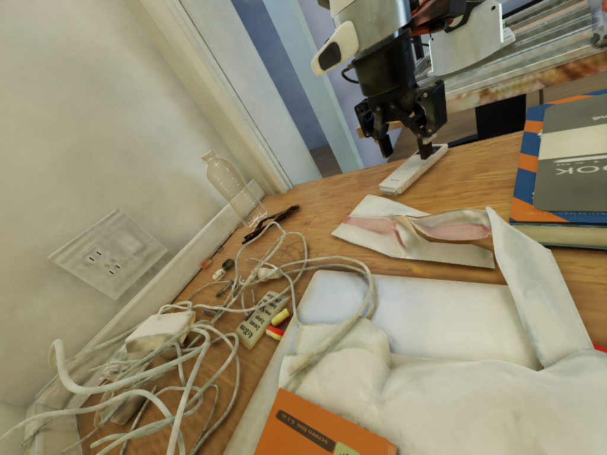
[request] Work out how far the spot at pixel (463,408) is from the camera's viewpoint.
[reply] 125 mm
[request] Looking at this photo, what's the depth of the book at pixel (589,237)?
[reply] 182 mm
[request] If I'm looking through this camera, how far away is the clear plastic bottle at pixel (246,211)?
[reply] 525 mm
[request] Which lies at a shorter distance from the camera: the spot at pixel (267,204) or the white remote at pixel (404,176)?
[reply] the white remote at pixel (404,176)
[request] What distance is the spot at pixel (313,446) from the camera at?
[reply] 149 mm
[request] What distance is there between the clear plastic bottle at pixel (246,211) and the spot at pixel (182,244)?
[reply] 163 mm
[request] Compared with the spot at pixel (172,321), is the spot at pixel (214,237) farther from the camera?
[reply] yes
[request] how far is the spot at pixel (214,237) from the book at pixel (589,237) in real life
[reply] 588 mm
